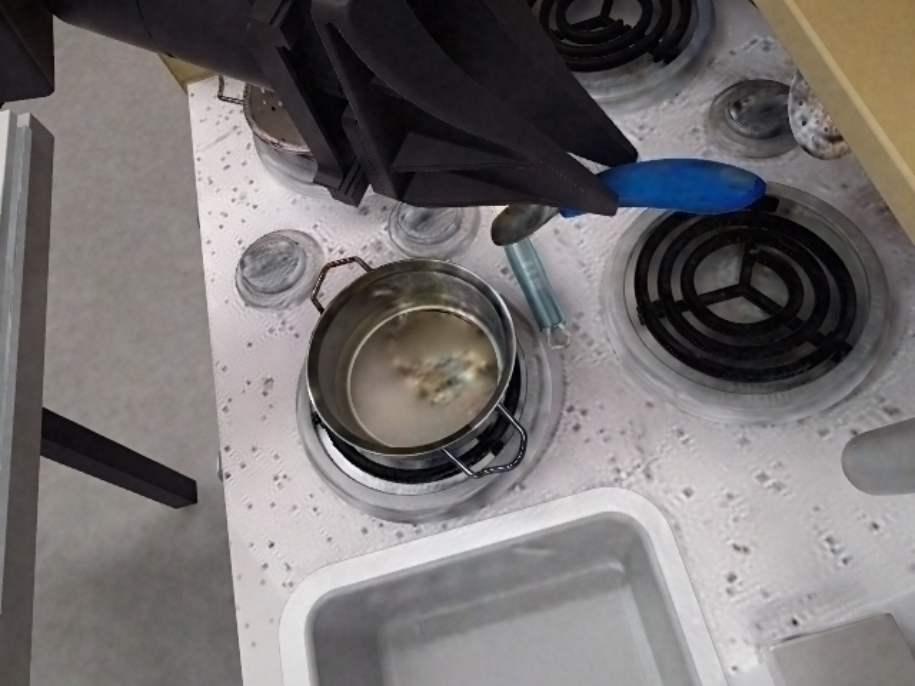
the blue handled utensil at pixel [688, 183] distance from lens ... 225 millimetres
the metal pot at pixel [432, 408] distance from lens ... 348 millimetres
required jaw opening for the stove knob at pixel [269, 265] ... 35 millimetres
breadth of the metal pot at pixel [432, 408] ... 98 millimetres
